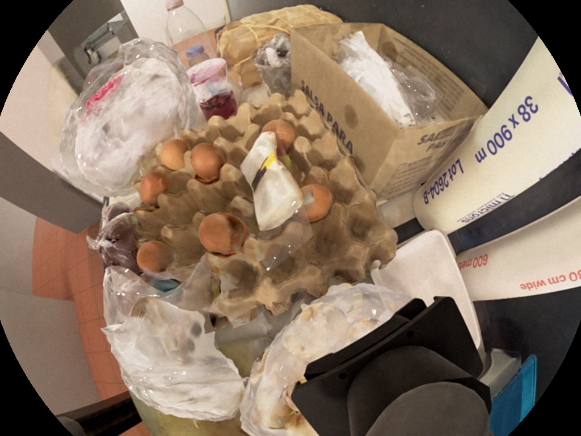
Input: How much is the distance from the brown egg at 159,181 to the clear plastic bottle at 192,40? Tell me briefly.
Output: Roughly 265 mm in a straight line.
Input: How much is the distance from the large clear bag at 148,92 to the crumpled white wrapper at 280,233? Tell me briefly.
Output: Roughly 264 mm in a straight line.
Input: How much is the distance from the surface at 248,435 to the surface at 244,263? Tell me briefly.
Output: Roughly 261 mm in a straight line.
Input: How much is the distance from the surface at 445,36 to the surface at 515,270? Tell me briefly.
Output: Roughly 312 mm in a straight line.
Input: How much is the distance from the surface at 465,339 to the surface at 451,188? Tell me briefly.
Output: Roughly 192 mm in a straight line.
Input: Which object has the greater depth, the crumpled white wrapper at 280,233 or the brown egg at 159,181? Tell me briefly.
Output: My answer is the brown egg.
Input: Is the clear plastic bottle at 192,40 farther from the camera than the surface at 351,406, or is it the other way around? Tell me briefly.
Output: Farther: the clear plastic bottle at 192,40
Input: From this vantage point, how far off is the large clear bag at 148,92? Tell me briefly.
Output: 211 mm or so.
